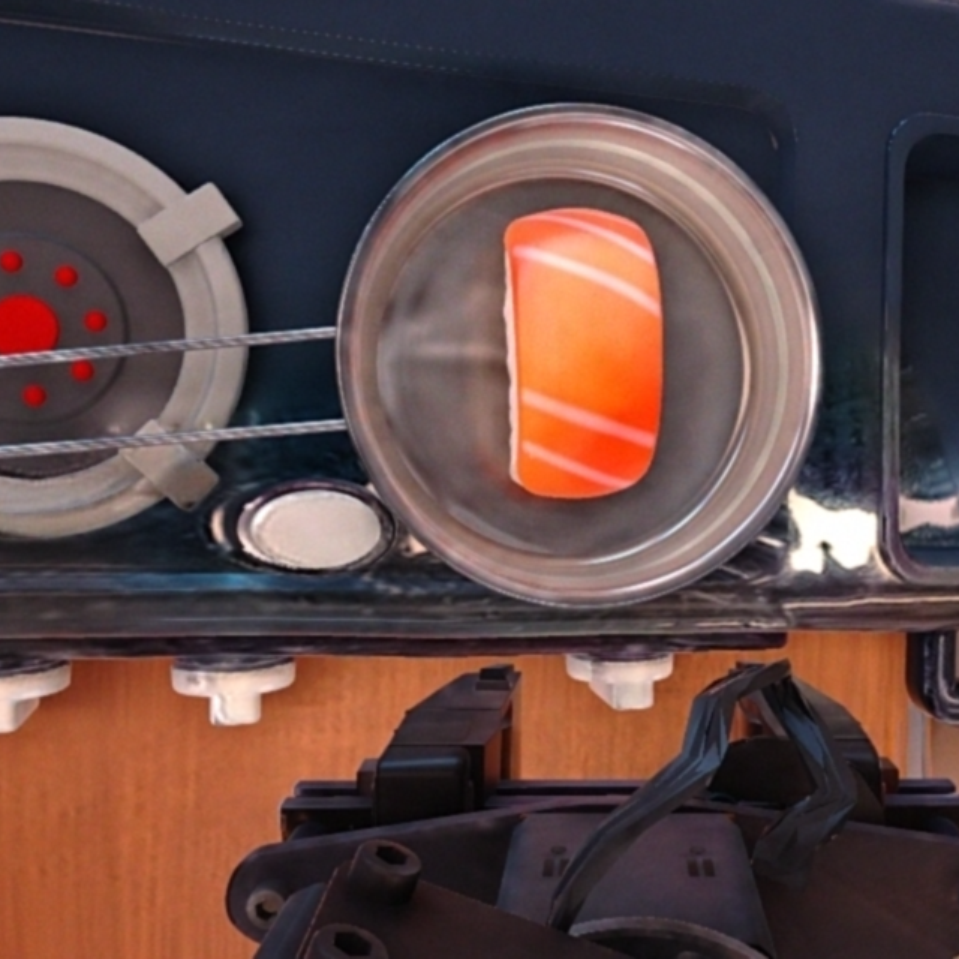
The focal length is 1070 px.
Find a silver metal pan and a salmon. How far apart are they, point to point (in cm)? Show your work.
Silver metal pan: pixel (402, 327), depth ≈ 22.4 cm
Salmon: pixel (606, 441), depth ≈ 20.8 cm
Difference across the image ≈ 4.9 cm
Depth difference = 22.4 - 20.8 = 1.6 cm
Straight-line distance = sqrt(difference across the image^2 + depth difference^2) = sqrt(4.9^2 + 1.6^2) = 5.2 cm
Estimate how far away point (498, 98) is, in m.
0.238
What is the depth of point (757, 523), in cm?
21.6
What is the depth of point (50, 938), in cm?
25.5
